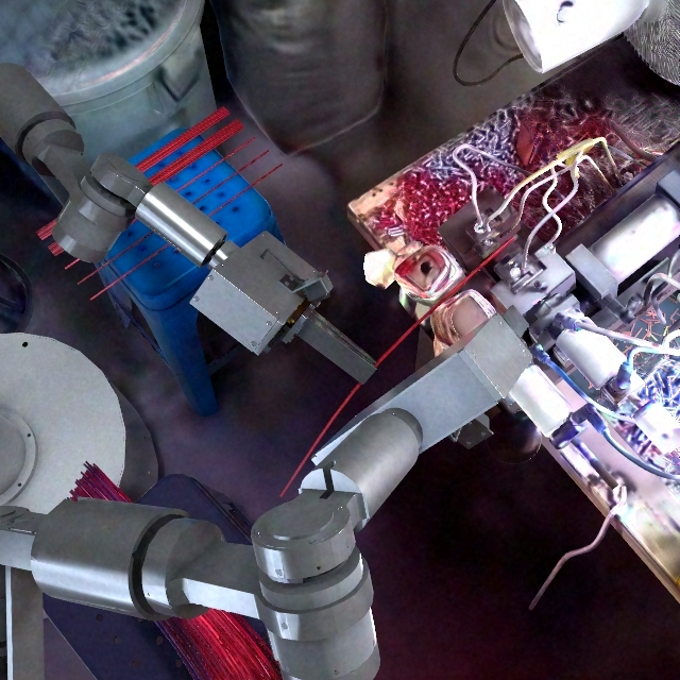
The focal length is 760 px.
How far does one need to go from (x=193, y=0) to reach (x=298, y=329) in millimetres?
926

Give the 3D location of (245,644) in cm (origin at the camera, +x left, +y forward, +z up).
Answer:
(12.6, 101.8, -40.8)

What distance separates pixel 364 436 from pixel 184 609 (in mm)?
156

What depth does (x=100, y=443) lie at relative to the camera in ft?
4.464

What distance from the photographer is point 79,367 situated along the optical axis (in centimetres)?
142.5

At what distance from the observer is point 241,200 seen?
1334mm

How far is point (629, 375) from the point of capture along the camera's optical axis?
2.164ft

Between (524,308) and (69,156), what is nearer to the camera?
(524,308)

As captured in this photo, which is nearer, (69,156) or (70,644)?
(69,156)

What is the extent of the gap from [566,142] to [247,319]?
520mm

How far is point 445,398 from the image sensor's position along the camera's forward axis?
0.523 m

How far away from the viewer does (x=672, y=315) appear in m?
0.865

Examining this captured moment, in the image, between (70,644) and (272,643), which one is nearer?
(272,643)

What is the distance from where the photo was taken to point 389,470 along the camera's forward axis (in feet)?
1.578

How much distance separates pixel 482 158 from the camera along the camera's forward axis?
0.984m

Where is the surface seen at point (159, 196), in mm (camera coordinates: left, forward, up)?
(179, 757, 143)

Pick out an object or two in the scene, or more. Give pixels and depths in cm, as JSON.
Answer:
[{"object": "blue plastic stool", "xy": [183, 354], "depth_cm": 143.0}]

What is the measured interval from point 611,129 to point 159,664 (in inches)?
37.05
